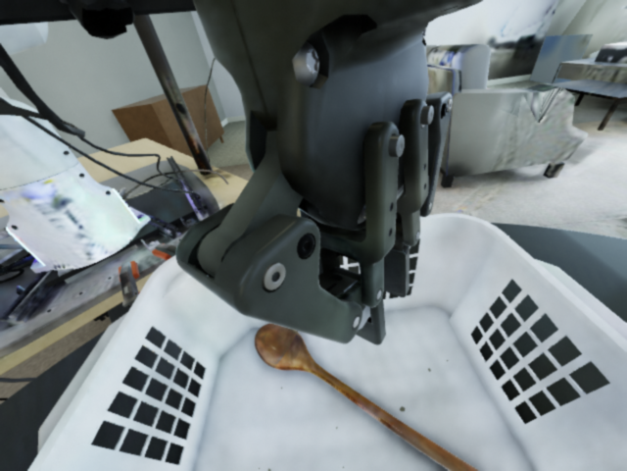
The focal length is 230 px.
- the wooden spoon at 286,347 distance from viewpoint: 24.0 cm.
- the spot at 13,386 depth (from camera): 104.3 cm.
- the spot at 504,209 depth value: 154.6 cm.
